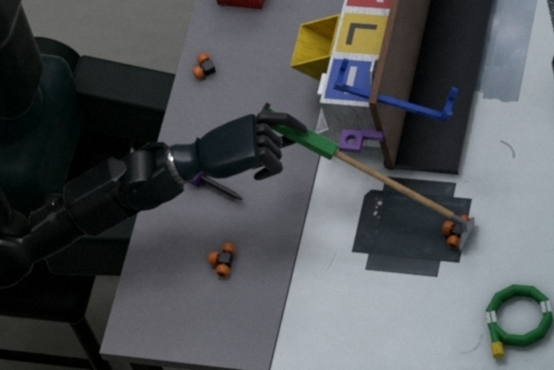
the hose, width
In metres, please. Round it.
0.1 m

What's the depth of the pegboard in this frame?
a. 2.1 m
b. 3.5 m
b

Can you tell how far the hose is from the camera?
a. 29.8 m
b. 3.3 m
c. 14.3 m
d. 6.9 m
b

Where along the depth axis is the hoe, counting from the camera?
a. 6.0 m
b. 3.4 m
c. 2.0 m
d. 1.1 m
b

